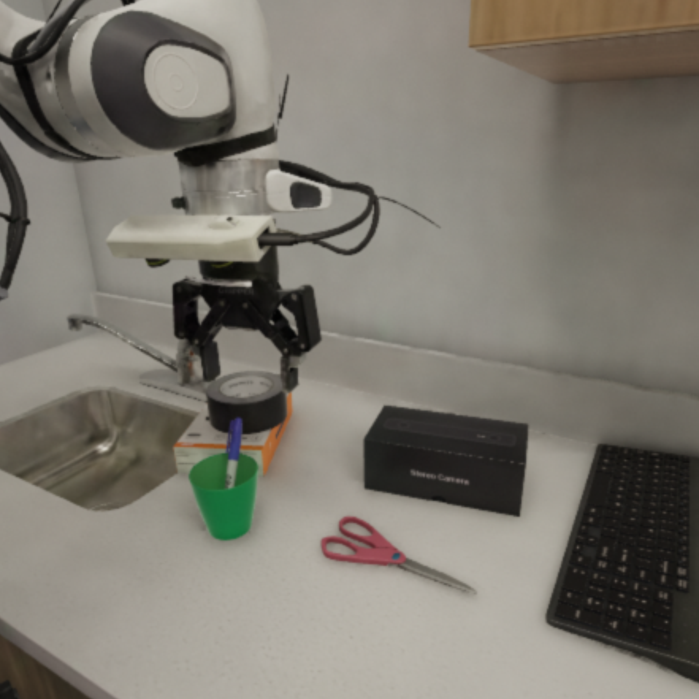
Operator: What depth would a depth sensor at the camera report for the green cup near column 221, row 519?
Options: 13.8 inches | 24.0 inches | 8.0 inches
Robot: 24.0 inches
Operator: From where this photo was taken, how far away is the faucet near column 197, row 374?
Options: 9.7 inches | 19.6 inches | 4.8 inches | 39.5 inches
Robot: 39.5 inches
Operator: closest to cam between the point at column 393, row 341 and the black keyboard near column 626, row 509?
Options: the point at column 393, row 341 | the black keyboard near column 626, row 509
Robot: the black keyboard near column 626, row 509
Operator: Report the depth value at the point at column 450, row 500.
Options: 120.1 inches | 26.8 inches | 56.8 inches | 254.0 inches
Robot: 26.8 inches
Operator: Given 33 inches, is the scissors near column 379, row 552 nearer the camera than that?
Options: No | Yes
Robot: Yes
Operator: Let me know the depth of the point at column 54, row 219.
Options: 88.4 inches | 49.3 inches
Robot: 49.3 inches
